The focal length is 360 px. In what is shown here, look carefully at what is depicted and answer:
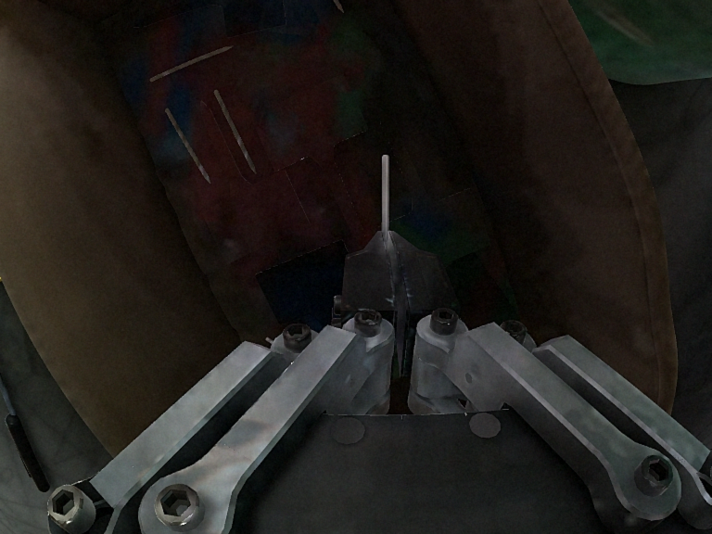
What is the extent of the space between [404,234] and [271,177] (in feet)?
0.29

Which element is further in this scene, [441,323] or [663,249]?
[663,249]

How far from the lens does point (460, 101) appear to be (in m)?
0.17

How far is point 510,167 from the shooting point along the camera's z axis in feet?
0.51

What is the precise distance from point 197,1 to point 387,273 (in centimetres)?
21.7

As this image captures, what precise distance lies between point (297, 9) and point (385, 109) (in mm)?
86

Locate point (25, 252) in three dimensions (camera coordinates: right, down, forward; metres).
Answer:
(-0.131, -0.006, 0.100)

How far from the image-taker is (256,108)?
204 millimetres

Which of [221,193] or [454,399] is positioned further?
[221,193]

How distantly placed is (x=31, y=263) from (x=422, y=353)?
147 millimetres

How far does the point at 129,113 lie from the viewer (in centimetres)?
19.9

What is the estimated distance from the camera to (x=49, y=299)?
10.7 cm

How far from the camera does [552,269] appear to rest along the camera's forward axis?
0.520 ft

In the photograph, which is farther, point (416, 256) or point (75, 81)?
point (75, 81)

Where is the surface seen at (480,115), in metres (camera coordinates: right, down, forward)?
(0.060, -0.073, 0.156)

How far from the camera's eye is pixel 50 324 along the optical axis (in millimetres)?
104

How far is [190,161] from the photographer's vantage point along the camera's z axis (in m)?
0.21
